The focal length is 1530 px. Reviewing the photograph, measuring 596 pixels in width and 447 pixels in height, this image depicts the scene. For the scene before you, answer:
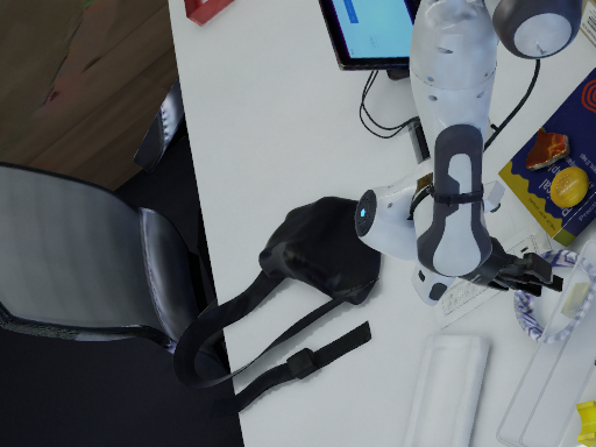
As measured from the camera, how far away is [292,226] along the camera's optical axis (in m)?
2.814

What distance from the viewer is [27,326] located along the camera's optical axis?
3001 mm

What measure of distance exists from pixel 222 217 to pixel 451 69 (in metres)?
1.242

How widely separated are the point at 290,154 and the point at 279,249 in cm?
28.4

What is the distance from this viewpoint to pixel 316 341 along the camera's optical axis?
8.982 ft

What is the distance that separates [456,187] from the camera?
6.478 ft

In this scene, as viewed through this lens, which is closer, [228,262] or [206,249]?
[228,262]

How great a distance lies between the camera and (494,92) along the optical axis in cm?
267.2

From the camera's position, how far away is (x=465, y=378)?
2.437 meters

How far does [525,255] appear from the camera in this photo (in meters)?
2.235

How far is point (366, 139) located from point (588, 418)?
812 mm

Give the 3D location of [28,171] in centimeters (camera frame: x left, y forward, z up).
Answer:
(58.8, 333.9, 11.3)

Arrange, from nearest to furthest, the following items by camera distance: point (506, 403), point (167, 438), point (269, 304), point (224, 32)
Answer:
point (506, 403) → point (269, 304) → point (224, 32) → point (167, 438)

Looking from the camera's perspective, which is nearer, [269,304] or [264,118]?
[269,304]

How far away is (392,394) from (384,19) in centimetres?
69.3

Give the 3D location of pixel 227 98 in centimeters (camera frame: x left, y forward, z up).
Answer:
(14.7, 320.7, 26.2)

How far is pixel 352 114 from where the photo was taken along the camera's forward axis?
2.911 metres
